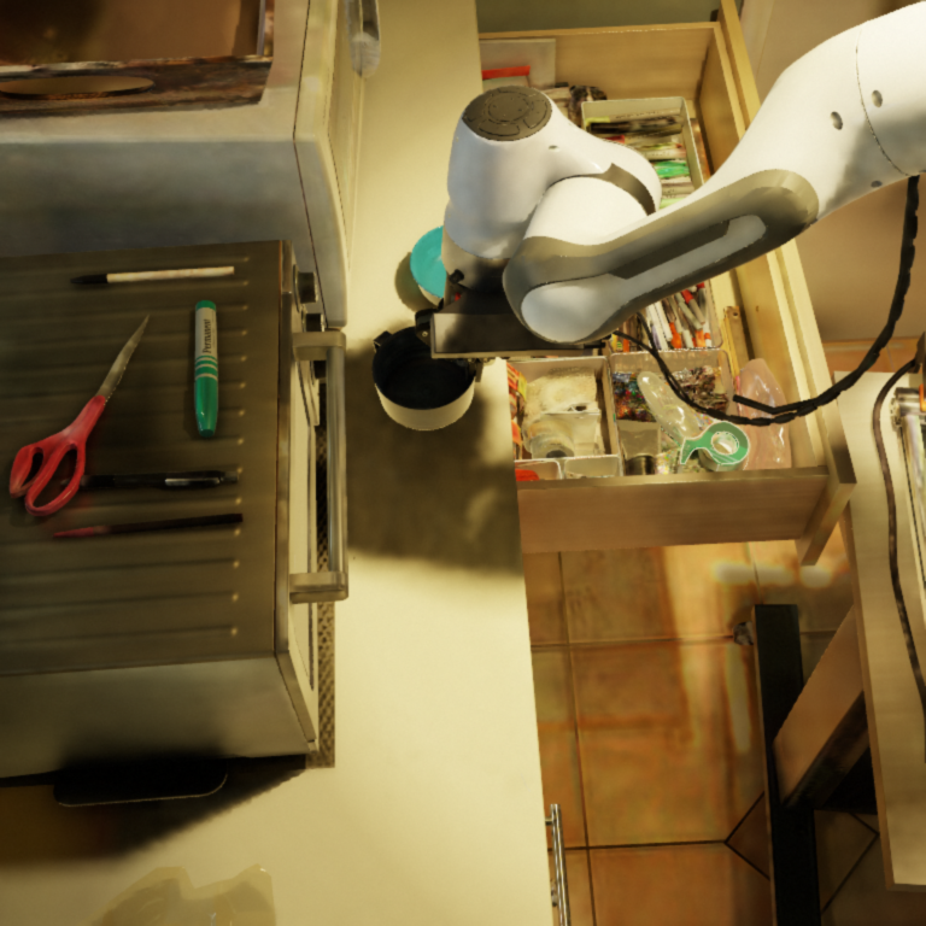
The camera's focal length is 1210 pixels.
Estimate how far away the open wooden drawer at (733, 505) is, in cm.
141.6
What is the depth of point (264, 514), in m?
0.964
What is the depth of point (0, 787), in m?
1.109
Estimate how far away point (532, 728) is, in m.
1.129
